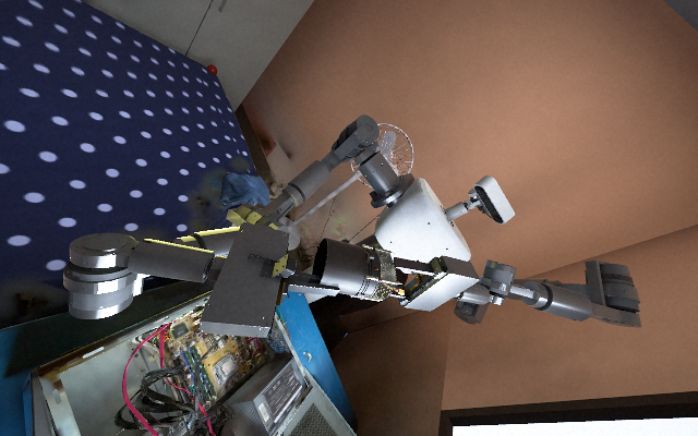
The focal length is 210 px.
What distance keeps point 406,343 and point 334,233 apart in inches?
41.53

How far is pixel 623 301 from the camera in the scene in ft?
1.687

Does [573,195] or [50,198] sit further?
[573,195]

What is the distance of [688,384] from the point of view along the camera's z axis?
0.480 m

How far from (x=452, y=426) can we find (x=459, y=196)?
1.206 m

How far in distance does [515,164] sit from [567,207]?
362mm

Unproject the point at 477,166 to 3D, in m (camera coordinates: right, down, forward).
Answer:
(0.846, -0.342, 1.394)

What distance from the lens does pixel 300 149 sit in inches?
82.93

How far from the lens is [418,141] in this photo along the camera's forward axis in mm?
1563

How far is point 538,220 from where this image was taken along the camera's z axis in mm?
1260

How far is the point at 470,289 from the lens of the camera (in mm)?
500

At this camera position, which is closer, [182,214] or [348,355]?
[182,214]

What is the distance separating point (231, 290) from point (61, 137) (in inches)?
39.18

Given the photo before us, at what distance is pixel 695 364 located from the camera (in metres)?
0.508

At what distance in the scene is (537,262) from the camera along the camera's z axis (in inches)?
50.14

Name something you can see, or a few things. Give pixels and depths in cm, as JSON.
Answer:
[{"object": "black cylinder", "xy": [329, 257], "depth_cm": 36.4}]

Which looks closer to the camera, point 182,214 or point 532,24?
point 182,214

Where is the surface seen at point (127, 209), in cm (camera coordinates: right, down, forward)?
(-83.2, -3.1, 79.2)
